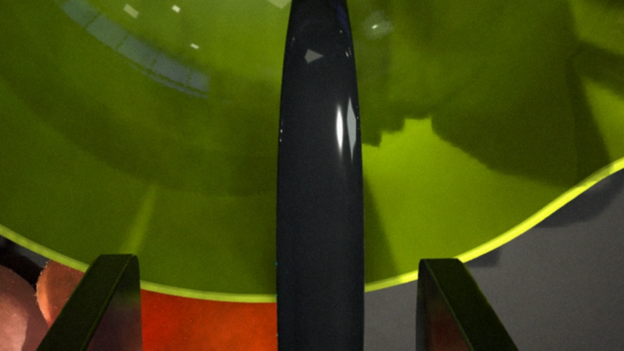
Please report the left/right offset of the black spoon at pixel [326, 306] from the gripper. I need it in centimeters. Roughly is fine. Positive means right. +1
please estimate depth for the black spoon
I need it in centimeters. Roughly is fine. 18
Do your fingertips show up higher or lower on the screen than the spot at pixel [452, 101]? lower
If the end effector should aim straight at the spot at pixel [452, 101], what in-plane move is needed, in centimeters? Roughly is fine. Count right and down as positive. [+5, -2]
